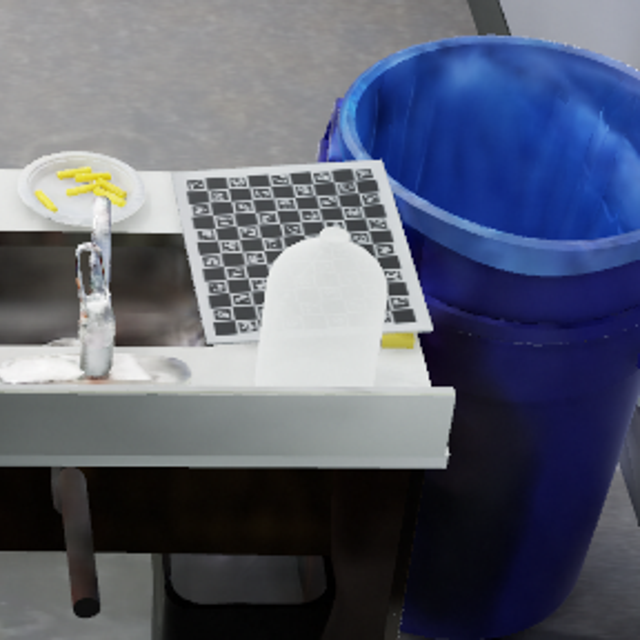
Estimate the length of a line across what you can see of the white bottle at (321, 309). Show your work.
Real size: about 15.4 cm
Edges: (264, 302), (383, 317)
Apparent size = sqrt((383 - 264)^2 + (317 - 302)^2) = 120 px
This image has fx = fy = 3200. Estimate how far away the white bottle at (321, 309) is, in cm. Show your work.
Distance from the camera = focal length * real size / apparent size = 3200 * 15.4 / 120 = 410.7 cm
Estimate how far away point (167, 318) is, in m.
4.583
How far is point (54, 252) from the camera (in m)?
4.518
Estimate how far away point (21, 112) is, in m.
6.318
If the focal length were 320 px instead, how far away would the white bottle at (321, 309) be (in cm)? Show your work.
Distance from the camera = focal length * real size / apparent size = 320 * 15.4 / 120 = 41.1 cm
